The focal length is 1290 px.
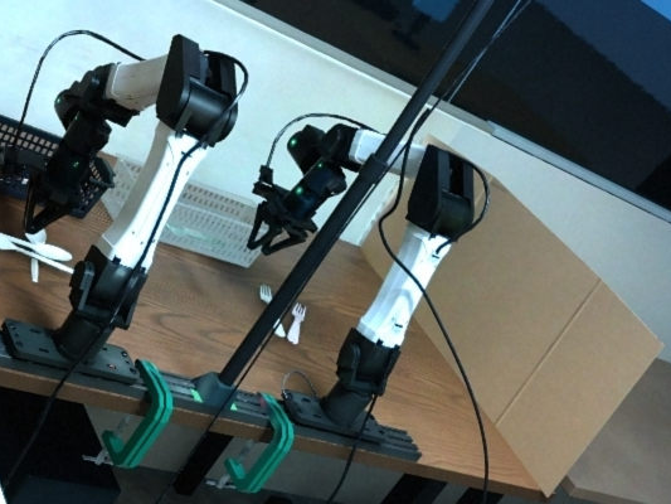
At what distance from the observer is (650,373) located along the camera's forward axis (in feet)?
11.813

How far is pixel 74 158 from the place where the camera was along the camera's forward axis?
191.6cm

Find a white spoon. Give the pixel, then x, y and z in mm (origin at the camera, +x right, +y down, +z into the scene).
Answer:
(61,253), at (-430, 3, 2019)

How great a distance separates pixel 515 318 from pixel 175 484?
100.9 cm

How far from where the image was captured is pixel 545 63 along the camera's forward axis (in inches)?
116.90

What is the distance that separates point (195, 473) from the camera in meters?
3.099

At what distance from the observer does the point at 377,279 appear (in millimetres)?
2884

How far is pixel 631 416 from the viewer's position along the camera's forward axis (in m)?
3.163

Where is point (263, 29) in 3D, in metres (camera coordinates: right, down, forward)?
(-0.141, -0.435, 2.533)

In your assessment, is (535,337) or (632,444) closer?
(535,337)

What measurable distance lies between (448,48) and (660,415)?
1.860 metres

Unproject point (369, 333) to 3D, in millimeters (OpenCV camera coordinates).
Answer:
(53, 128, 2034)

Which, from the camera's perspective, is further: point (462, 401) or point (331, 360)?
point (462, 401)

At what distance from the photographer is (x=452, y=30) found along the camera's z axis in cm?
279.1

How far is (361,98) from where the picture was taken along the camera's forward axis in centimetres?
274.7

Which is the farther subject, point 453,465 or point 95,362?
point 453,465

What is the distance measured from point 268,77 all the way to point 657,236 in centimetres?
136.0

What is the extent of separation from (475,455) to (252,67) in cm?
87.4
